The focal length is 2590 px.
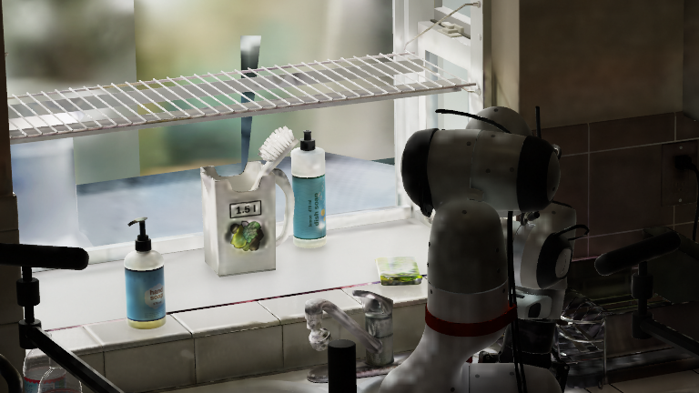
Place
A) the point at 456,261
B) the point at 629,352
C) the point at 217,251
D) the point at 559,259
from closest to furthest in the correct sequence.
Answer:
the point at 456,261
the point at 559,259
the point at 629,352
the point at 217,251

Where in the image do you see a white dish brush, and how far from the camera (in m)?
[282, 137], 4.491 m

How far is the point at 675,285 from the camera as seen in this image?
14.514 feet

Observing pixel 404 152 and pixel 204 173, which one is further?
pixel 204 173

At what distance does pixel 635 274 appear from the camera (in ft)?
12.643

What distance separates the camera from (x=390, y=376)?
358.7cm

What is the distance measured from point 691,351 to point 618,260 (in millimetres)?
172

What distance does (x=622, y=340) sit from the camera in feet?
13.660

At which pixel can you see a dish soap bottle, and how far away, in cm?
(306,203), 463.5 cm

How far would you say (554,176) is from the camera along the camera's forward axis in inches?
138.00

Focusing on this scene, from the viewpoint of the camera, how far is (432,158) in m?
3.516

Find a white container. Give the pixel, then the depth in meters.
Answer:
(244, 222), 4.502 meters

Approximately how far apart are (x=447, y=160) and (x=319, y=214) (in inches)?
45.61

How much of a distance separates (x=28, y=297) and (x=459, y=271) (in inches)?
23.76

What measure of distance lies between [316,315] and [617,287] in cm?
68.9

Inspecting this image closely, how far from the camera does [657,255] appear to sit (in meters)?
3.860

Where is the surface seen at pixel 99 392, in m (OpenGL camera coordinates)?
(-0.325, -0.255, -3.367)

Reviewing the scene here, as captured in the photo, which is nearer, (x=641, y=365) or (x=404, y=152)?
(x=404, y=152)

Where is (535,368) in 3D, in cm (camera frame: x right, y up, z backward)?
(25.8, -23.9, -358.1)

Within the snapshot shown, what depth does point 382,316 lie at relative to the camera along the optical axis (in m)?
4.291
